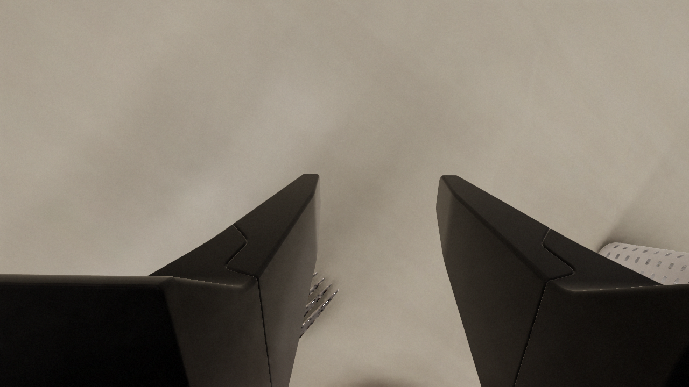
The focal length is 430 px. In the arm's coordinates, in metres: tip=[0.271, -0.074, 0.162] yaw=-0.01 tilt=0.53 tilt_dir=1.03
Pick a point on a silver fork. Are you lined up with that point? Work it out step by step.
Silver fork: at (325, 303)
Where the gripper would land: (291, 175)
Offset right in the picture ≈ 0.020 m
Offset up in the picture ≈ -0.076 m
Picture right, in the arm's axes = (cos(yaw), sin(yaw)) = (cos(-0.01), sin(-0.01)) = (1.000, -0.010)
Picture up, in the arm's axes = (-sin(yaw), cos(yaw)) = (0.010, 1.000)
Move = offset right × picture right + offset up × picture up = 0.020 × (1.000, -0.010) + (-0.076) × (0.010, 1.000) = (0.019, -0.076) m
New position = tip + move = (0.271, -0.074) + (0.019, -0.076) = (0.290, -0.150) m
Length of the move = √(0.019² + (-0.076)²) = 0.078 m
Lined up (within 0.02 m)? 0.078 ≥ 0.02, so no
